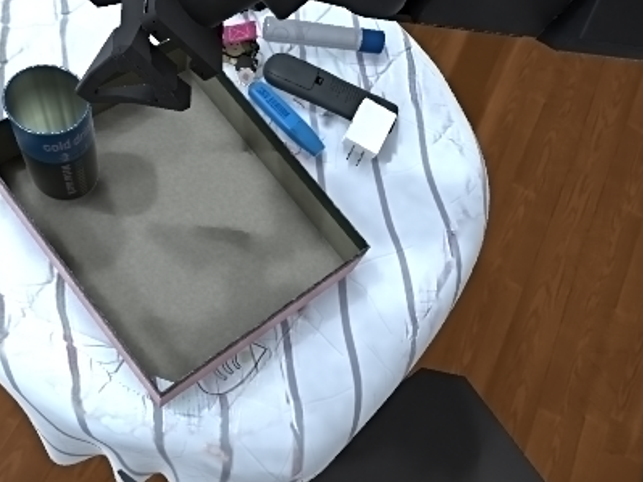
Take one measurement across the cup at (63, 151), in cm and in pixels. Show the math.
Actual span ≈ 12.4 cm
Endpoints: (31, 66), (81, 198)
Span in the image = √((81 − 31)² + (198 − 66)²) = 141 px
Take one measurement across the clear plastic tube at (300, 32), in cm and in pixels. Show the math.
Actual span ≈ 11.2 cm
Endpoints: (262, 28), (360, 40)
Span in the image = √((360 − 262)² + (40 − 28)²) = 99 px
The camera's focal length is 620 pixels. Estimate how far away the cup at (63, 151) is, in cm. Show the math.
Depth = focal length × actual span / span in the image = 620 × 12.4 / 141 = 54.5 cm
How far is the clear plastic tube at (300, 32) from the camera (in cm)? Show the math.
Depth = focal length × actual span / span in the image = 620 × 11.2 / 99 = 70.1 cm
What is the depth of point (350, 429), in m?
0.610
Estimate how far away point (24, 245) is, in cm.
58.4
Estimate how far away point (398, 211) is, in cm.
66.9
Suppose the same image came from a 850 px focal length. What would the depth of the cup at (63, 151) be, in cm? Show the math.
Depth = focal length × actual span / span in the image = 850 × 12.4 / 141 = 74.8 cm
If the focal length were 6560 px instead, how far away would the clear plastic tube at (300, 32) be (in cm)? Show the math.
Depth = focal length × actual span / span in the image = 6560 × 11.2 / 99 = 742.1 cm
